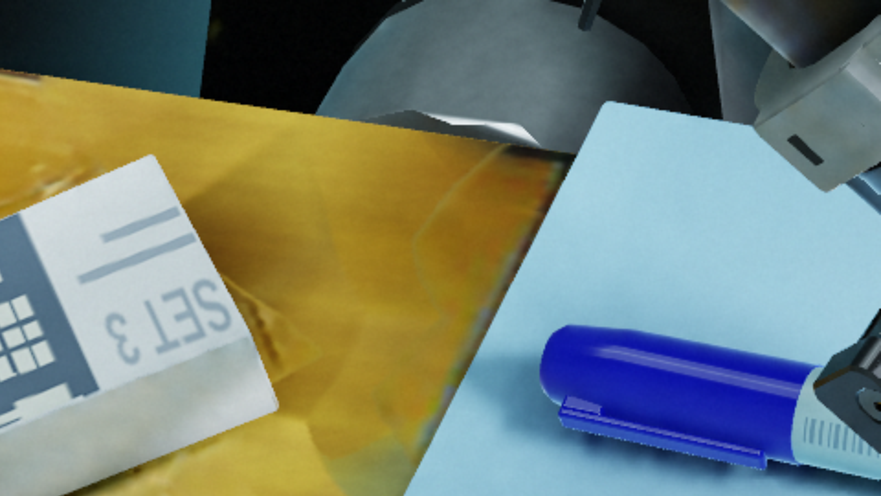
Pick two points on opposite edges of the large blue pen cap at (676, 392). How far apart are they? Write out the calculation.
True size ≈ 1.7 cm
Edge pixels: (666, 447), (687, 338)
Size in the image = √((687 − 666)² + (447 − 338)²) = 111 px
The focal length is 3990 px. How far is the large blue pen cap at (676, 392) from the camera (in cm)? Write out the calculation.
Distance from the camera = focal length × true size ÷ size in the image = 3990 × 1.7 ÷ 111 = 61.1 cm
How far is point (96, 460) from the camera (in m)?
0.65
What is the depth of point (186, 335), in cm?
63.8
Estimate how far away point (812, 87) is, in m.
0.44
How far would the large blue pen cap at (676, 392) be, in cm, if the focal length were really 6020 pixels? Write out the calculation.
Distance from the camera = focal length × true size ÷ size in the image = 6020 × 1.7 ÷ 111 = 92.2 cm
